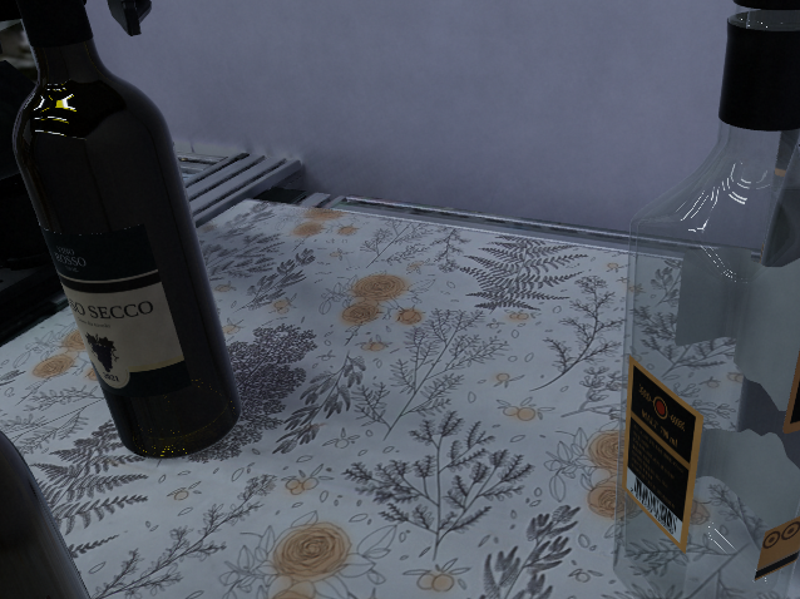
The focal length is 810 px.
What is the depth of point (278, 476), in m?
0.466
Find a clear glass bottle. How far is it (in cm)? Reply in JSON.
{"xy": [765, 308], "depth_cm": 25.4}
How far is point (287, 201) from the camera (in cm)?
84.5
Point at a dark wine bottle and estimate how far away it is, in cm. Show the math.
Pixel: (141, 226)
Opposite edges: (47, 246), (188, 195)
Apparent size = √((188 − 47)² + (246 − 195)²) = 150 px
Real size ≈ 7.4 cm
Depth = focal length × real size / apparent size = 810 × 7.4 / 150 = 40.0 cm
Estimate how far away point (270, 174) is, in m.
0.877
